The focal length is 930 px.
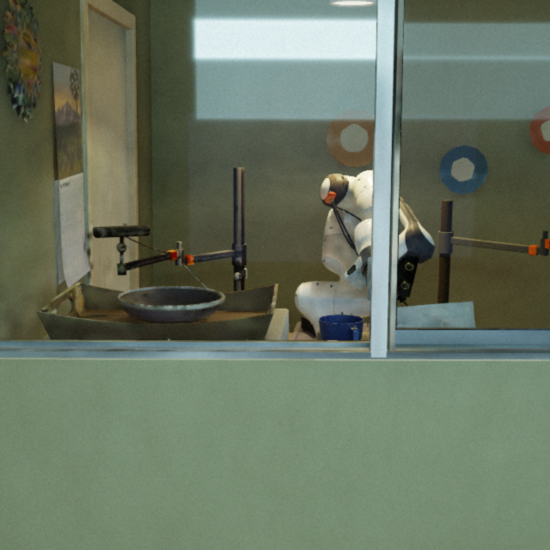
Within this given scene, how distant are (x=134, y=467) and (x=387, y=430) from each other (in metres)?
0.490

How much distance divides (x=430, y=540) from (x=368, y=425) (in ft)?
0.864

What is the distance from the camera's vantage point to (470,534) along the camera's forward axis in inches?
70.97

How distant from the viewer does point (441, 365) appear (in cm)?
174.8

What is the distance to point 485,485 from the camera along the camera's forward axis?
1786 millimetres

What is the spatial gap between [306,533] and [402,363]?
38.4cm

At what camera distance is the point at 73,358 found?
1745 millimetres

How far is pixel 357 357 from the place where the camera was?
1.738m

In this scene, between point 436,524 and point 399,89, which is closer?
point 399,89

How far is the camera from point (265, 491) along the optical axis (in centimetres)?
179.2

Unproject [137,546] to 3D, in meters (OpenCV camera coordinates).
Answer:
(-0.269, 0.530, 1.812)

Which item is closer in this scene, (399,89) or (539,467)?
(399,89)

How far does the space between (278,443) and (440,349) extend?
0.362 meters

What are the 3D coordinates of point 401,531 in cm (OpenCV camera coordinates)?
(24.6, 49.9, 180.3)

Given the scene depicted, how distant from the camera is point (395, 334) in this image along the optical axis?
70.34 inches

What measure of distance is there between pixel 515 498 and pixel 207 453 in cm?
60.0

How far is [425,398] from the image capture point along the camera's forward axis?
175.9cm

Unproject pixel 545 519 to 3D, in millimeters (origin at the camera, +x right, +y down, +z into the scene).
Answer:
(523, 474, 1797)

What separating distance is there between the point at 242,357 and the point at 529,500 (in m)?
0.621

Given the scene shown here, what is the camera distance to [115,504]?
1799 millimetres
